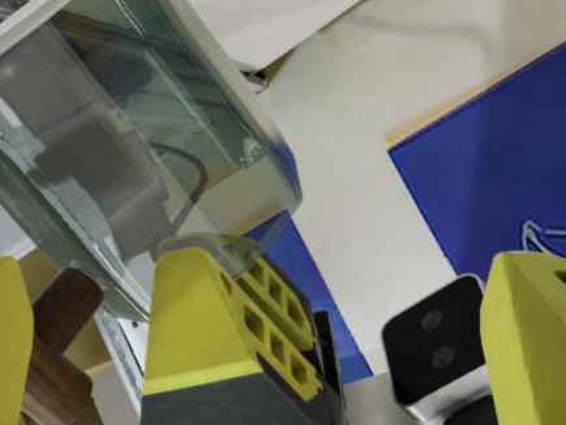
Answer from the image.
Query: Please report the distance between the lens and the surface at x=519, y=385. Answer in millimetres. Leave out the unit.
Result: 89
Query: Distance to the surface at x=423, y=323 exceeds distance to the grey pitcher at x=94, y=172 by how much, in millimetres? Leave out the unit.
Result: 61
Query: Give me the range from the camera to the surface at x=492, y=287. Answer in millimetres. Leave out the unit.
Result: 97
